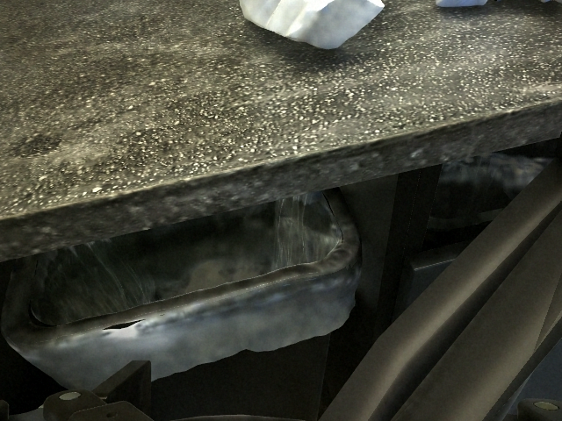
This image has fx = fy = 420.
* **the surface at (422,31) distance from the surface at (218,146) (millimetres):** 237
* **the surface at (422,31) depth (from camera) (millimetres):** 387
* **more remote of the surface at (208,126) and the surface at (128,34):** surface at (128,34)
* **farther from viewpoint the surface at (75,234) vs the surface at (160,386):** surface at (160,386)
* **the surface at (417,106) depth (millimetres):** 296
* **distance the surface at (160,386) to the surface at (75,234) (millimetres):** 374
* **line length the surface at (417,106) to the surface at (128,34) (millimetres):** 306
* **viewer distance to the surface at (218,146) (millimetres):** 278
